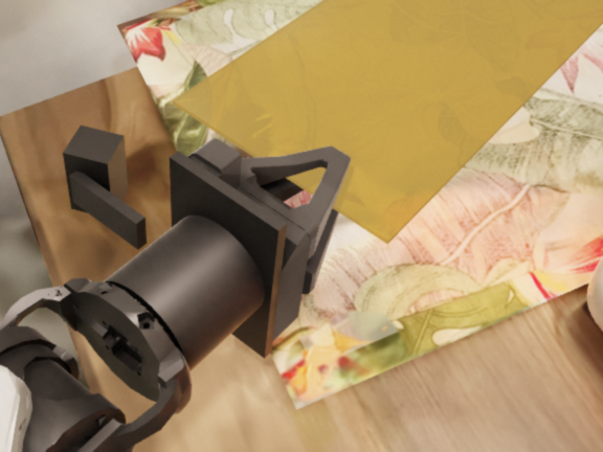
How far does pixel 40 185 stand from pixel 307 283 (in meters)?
0.224

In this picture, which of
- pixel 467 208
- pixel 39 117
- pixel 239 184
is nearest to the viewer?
pixel 239 184

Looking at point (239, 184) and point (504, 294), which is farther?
point (504, 294)

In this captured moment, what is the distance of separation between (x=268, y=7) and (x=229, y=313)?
0.323 m

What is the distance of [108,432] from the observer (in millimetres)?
339

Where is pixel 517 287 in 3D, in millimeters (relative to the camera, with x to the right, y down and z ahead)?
(127, 36, 512)

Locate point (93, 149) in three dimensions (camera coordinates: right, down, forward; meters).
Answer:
(-0.105, -0.039, 0.437)

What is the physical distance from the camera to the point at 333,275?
52.0cm

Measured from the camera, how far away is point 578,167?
0.555 meters

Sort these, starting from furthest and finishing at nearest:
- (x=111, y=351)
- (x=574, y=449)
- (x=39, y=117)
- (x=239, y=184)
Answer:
(x=39, y=117)
(x=574, y=449)
(x=239, y=184)
(x=111, y=351)

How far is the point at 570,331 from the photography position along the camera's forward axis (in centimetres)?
49.9

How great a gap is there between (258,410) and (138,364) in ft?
0.347

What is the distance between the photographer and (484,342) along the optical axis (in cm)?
49.7

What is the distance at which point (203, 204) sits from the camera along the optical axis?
15.71 inches

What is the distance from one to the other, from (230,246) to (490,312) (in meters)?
0.183

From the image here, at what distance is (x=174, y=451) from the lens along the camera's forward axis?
468mm

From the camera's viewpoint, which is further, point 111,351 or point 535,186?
point 535,186

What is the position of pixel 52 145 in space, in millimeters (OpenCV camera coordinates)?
(-169, -54, 583)

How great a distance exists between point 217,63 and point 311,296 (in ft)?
0.633

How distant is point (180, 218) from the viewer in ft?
1.379

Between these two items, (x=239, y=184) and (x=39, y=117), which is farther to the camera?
(x=39, y=117)

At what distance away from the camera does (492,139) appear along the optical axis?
1.869 feet
